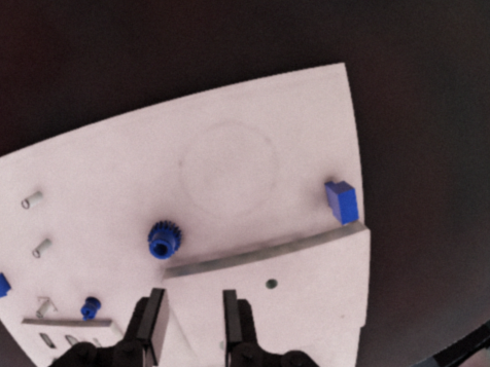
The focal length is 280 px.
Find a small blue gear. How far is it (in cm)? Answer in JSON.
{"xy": [162, 236], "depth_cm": 16.3}
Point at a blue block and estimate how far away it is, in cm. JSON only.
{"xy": [338, 196], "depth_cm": 14.8}
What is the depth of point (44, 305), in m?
0.19
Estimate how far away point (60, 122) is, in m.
0.17
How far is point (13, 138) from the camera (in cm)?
17.4
